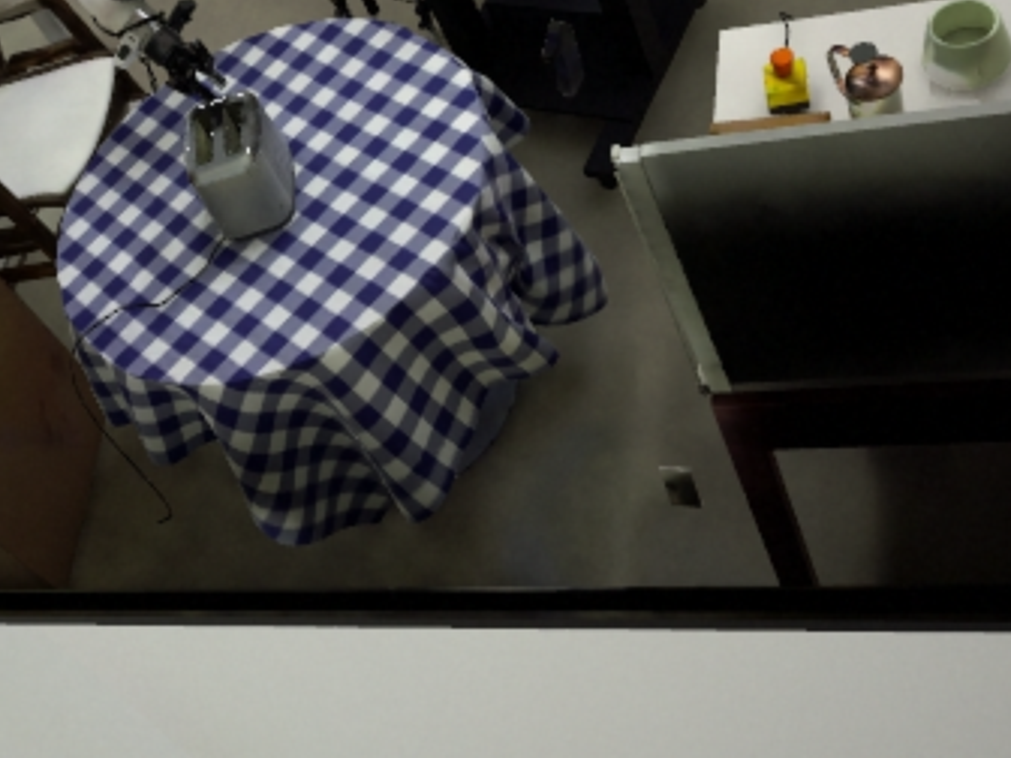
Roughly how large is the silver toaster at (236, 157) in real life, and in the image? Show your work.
Actual size ≈ 27.0 cm
Opposite edges: (217, 99), (262, 234)
Size in pixels = √((262 - 217)² + (234 - 99)²) = 142 px
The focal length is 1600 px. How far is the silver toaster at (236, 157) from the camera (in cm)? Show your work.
Depth = focal length × actual size / size in pixels = 1600 × 27.0 / 142 = 304.2 cm
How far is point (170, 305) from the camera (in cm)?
303.4
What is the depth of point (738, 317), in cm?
231.7
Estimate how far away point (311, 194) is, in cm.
306.9
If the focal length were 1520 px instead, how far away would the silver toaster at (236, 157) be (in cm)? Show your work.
Depth = focal length × actual size / size in pixels = 1520 × 27.0 / 142 = 289.0 cm
